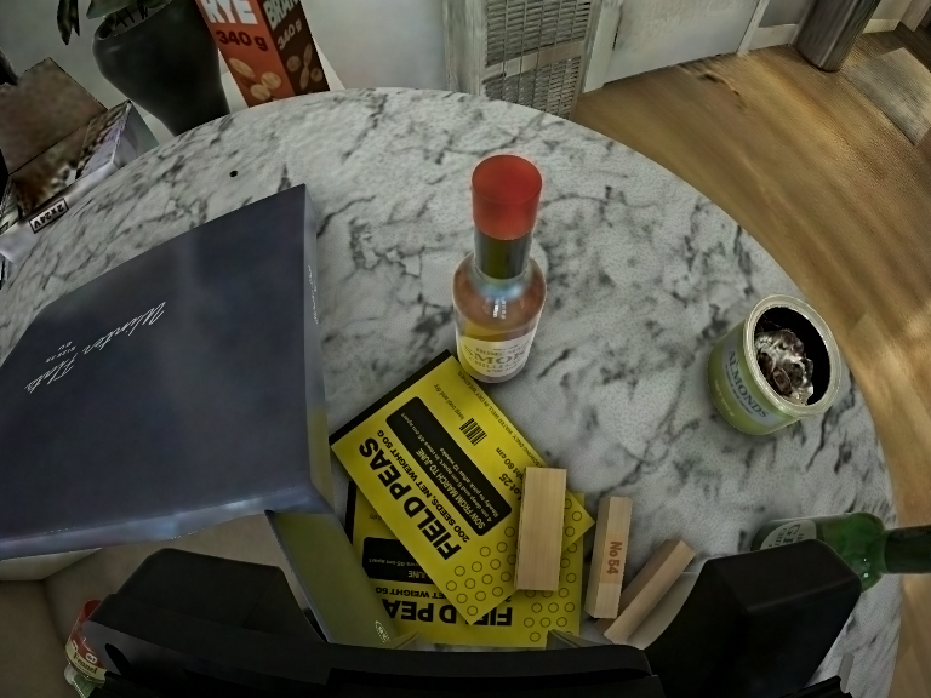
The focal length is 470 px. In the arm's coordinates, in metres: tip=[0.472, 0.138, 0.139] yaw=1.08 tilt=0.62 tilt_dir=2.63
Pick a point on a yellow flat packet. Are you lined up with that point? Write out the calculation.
Yellow flat packet: at (513, 625)
Spot straight below the gripper: (479, 586)
Offset right in the image ≈ 0.021 m
Offset up in the image ≈ -0.026 m
Image right, in the arm's axes = (cos(yaw), sin(yaw)) = (cos(1.08), sin(1.08)) = (0.471, 0.882)
Image up, in the arm's axes = (-sin(yaw), cos(yaw)) = (-0.882, 0.471)
Move = offset right · image right + offset up · image up = 0.021 · (0.471, 0.882) + (-0.026) · (-0.882, 0.471) = (0.033, 0.006) m
Target = tip + move = (0.472, 0.138) + (0.033, 0.006) = (0.505, 0.144) m
Length of the move = √(0.033² + 0.006²) = 0.034 m
Lined up (within 0.02 m)? 0.034 ≥ 0.02, so no
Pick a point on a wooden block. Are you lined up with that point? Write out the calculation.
Wooden block: at (547, 548)
Spot straight below the gripper: (479, 586)
Offset right in the image ≈ 0.040 m
Offset up in the image ≈ 0.025 m
Image right, in the arm's axes = (cos(yaw), sin(yaw)) = (cos(1.08), sin(1.08)) = (0.471, 0.882)
Image up, in the arm's axes = (-sin(yaw), cos(yaw)) = (-0.882, 0.471)
Move = offset right · image right + offset up · image up = 0.040 · (0.471, 0.882) + 0.025 · (-0.882, 0.471) = (-0.003, 0.047) m
Target = tip + move = (0.472, 0.138) + (-0.003, 0.047) = (0.469, 0.185) m
Length of the move = √((-0.003)² + 0.047²) = 0.047 m
Lined up (within 0.02 m)? 0.047 ≥ 0.02, so no
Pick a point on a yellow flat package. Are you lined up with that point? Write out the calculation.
Yellow flat package: at (440, 432)
Spot straight below the gripper: (479, 586)
Offset right in the image ≈ -0.025 m
Offset up in the image ≈ 0.100 m
Image right, in the arm's axes = (cos(yaw), sin(yaw)) = (cos(1.08), sin(1.08)) = (0.471, 0.882)
Image up, in the arm's axes = (-sin(yaw), cos(yaw)) = (-0.882, 0.471)
Move = offset right · image right + offset up · image up = -0.025 · (0.471, 0.882) + 0.100 · (-0.882, 0.471) = (-0.100, 0.025) m
Target = tip + move = (0.472, 0.138) + (-0.100, 0.025) = (0.372, 0.163) m
Length of the move = √((-0.100)² + 0.025²) = 0.103 m
Lined up (within 0.02 m)? 0.103 ≥ 0.02, so no
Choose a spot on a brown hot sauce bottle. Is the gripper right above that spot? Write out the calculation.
Brown hot sauce bottle: at (484, 291)
Spot straight below the gripper: (479, 586)
Offset right in the image ≈ 0.001 m
Offset up in the image ≈ 0.146 m
Image right, in the arm's axes = (cos(yaw), sin(yaw)) = (cos(1.08), sin(1.08)) = (0.471, 0.882)
Image up, in the arm's axes = (-sin(yaw), cos(yaw)) = (-0.882, 0.471)
Move = offset right · image right + offset up · image up = 0.001 · (0.471, 0.882) + 0.146 · (-0.882, 0.471) = (-0.128, 0.070) m
Target = tip + move = (0.472, 0.138) + (-0.128, 0.070) = (0.344, 0.208) m
Length of the move = √((-0.128)² + 0.070²) = 0.146 m
Lined up (within 0.02 m)? 0.146 ≥ 0.02, so no
